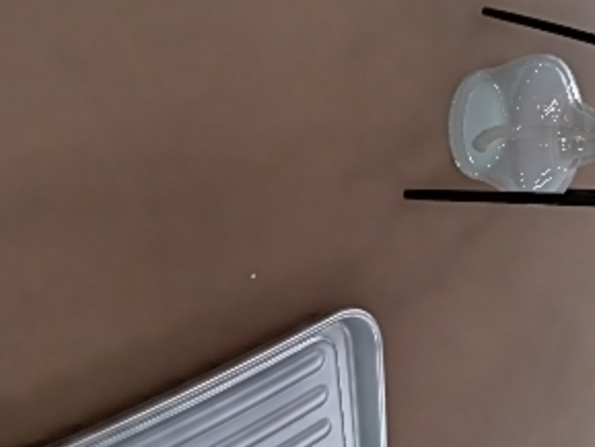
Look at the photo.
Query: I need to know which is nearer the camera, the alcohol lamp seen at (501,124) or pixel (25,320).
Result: Pixel (25,320).
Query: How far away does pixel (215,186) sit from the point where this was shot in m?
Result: Around 0.215 m.
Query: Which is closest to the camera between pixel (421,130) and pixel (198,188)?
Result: Pixel (198,188).
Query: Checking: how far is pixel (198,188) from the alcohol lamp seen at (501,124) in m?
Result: Around 0.144 m.
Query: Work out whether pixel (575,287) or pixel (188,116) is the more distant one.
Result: Pixel (575,287).
